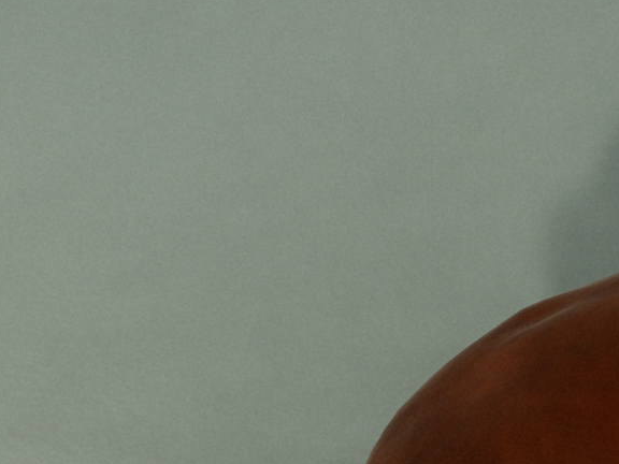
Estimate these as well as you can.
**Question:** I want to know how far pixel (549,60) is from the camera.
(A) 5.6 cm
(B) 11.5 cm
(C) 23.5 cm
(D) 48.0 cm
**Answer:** (C) 23.5 cm

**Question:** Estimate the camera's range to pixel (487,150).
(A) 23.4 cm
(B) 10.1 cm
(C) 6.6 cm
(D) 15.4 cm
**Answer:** (A) 23.4 cm

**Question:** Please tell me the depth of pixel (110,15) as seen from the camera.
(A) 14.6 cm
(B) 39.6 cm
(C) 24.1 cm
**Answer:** (C) 24.1 cm

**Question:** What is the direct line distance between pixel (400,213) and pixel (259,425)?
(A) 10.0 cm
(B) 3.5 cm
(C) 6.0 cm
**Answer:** (C) 6.0 cm

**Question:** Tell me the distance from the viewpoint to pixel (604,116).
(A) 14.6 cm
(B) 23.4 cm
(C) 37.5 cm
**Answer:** (B) 23.4 cm

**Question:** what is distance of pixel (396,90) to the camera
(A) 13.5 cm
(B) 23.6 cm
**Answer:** (B) 23.6 cm

